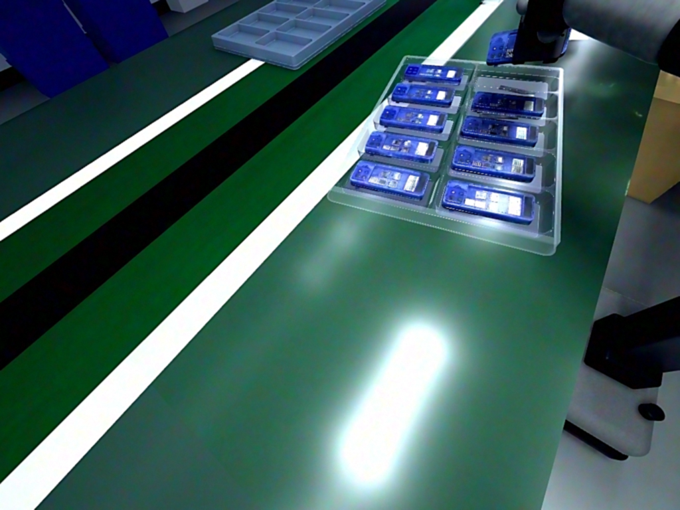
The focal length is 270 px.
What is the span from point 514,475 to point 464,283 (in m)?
0.203

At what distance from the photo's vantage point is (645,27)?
212 millimetres

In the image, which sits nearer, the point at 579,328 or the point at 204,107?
the point at 579,328

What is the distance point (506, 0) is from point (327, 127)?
2.547 feet

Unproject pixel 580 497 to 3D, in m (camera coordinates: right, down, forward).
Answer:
(0.709, 0.715, 0.785)

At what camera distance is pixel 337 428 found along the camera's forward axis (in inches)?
11.41

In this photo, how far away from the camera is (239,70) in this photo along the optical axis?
2.438 ft

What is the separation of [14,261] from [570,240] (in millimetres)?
895

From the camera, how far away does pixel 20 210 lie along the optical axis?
52.6cm

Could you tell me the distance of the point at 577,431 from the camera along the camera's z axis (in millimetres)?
787

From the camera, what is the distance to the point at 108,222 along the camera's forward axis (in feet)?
1.595

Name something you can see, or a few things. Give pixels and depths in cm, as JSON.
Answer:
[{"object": "blue phone", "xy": [505, 209], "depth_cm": 40.5}]

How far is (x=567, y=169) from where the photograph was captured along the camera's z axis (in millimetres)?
447

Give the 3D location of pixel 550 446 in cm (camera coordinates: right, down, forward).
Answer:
(21.0, 19.1, 26.5)

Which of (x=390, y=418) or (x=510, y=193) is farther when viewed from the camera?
(x=510, y=193)

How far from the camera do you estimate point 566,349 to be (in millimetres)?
308

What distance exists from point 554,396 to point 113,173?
32.43 inches

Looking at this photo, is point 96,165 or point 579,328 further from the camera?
point 96,165
